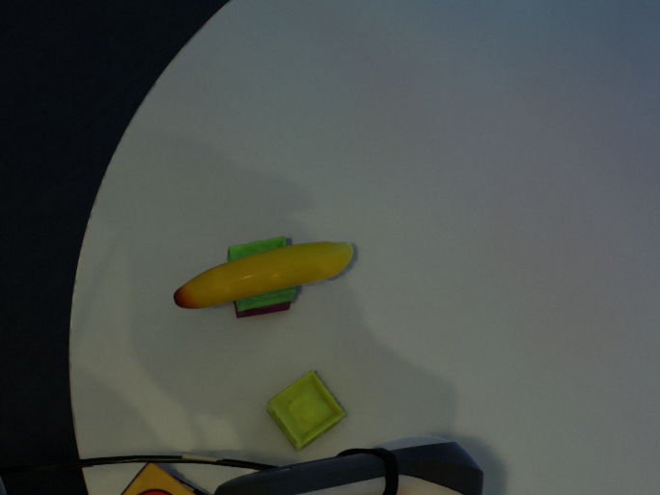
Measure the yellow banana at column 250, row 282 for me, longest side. It's 0.17 meters long.
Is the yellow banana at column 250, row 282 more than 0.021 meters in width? yes
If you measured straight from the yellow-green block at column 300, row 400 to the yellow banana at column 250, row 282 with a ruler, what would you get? Close to 0.14 meters.
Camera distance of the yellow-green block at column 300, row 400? The camera is 1.62 meters from the yellow-green block at column 300, row 400.
